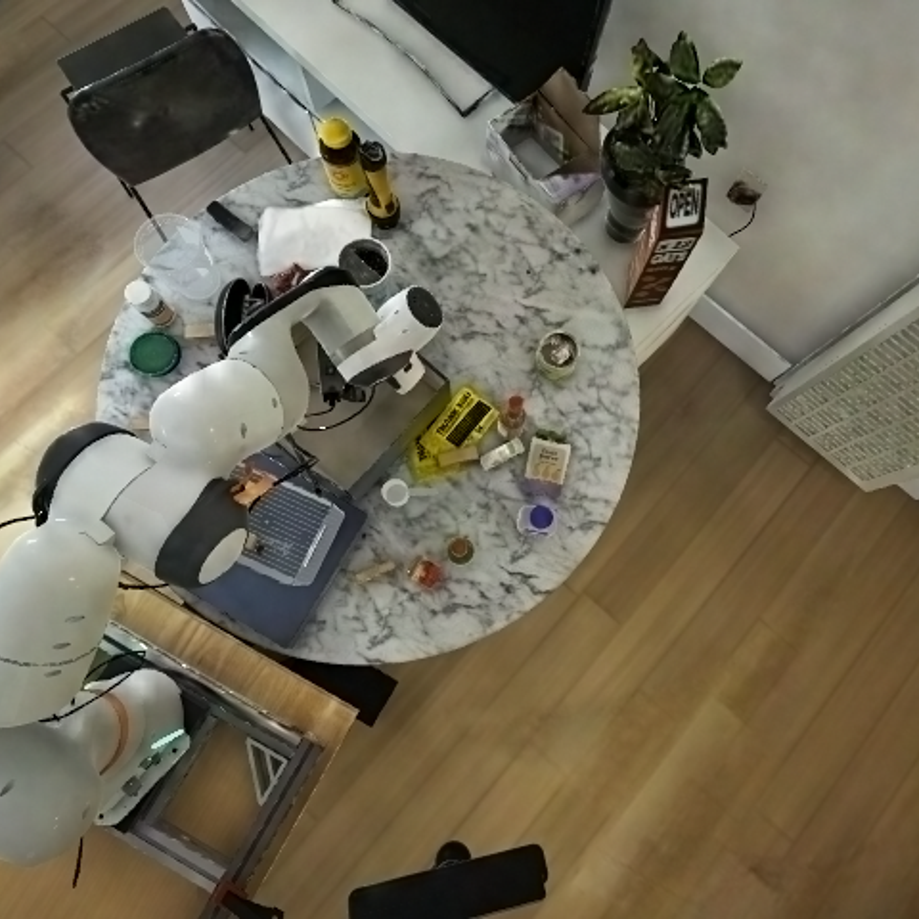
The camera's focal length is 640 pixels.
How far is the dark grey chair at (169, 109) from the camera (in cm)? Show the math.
Physical span ≈ 42.4 cm
Edge pixels: (84, 147), (254, 73)
Apparent span = √((254 - 84)² + (147 - 73)²) = 185 px
Distance = focal length · physical span / apparent span = 640 · 42.4 / 185 = 146.7 cm
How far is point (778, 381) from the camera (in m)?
2.080
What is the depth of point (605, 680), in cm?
187.8
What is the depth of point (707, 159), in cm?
160.6
